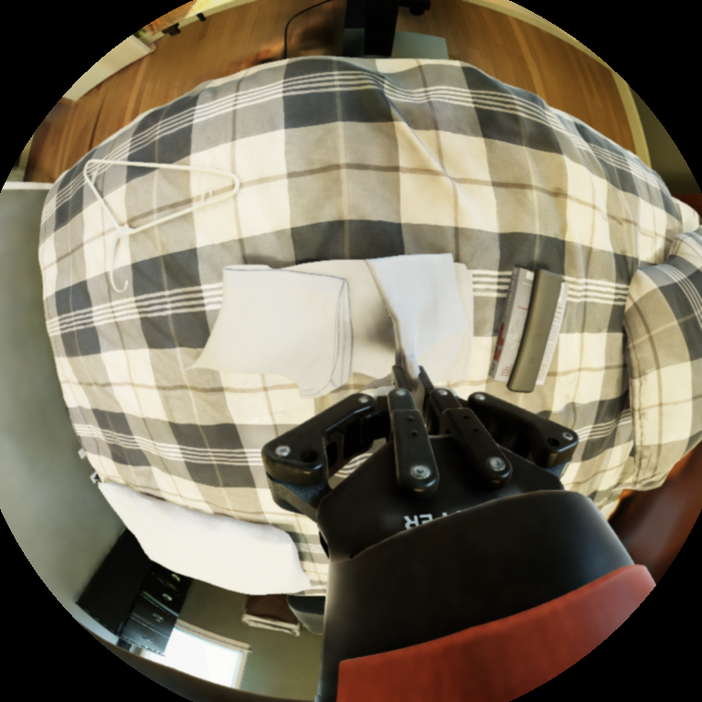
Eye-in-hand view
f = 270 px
Operator: Shift the hand to face the dark elongated box at (549, 297): how much over and up or down (centimetres)? Say it as you would aloud.
Robot: right twenty-four centimetres; up five centimetres
Operator: How far am I from the grey paperback at (508, 348), measured at the fingertips (centimetres)? Say it as you would aloud.
Robot: twenty-six centimetres
Operator: How much further along its pointing direction must the tool tip go to reach the level of the dark elongated box at (549, 297) (centimetres)? Say it as you would aloud.
Robot: sixteen centimetres
